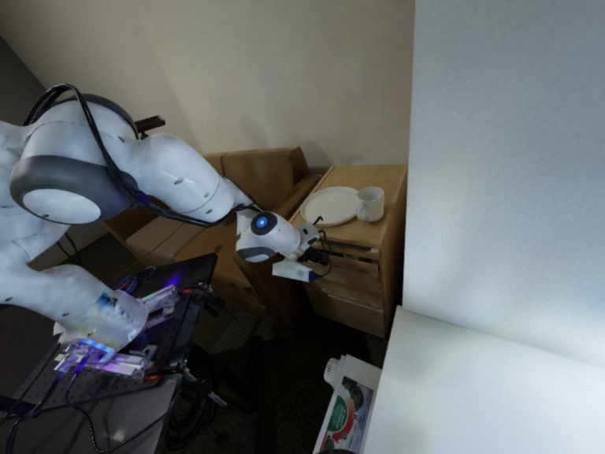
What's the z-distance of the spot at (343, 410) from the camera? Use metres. Approximately 0.509 m.
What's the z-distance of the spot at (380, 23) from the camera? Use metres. Approximately 0.901 m.
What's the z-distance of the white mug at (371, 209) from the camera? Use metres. Approximately 0.745 m.
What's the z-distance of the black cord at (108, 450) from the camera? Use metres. Approximately 0.436 m.
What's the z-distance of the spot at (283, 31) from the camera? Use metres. Approximately 1.082 m.
